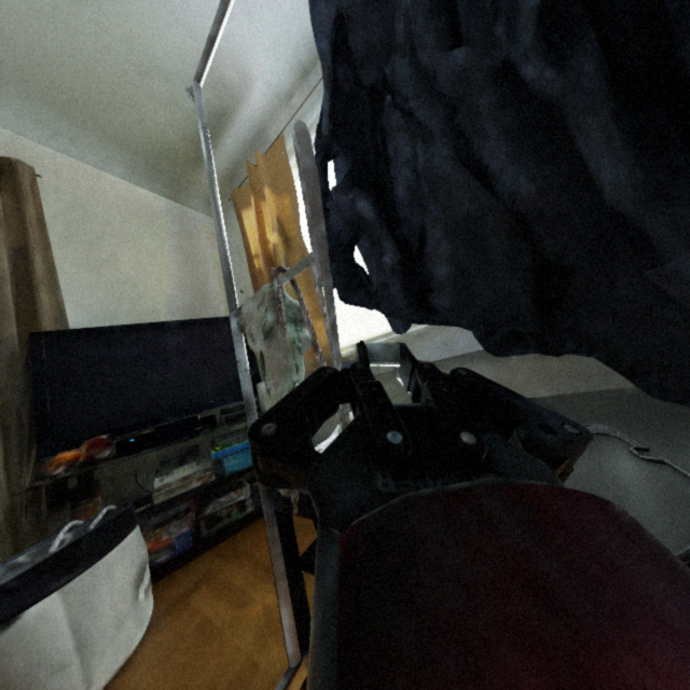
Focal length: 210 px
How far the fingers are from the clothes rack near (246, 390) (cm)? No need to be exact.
Straight-line range from the fingertips to the clothes rack near (246, 390): 44 cm.
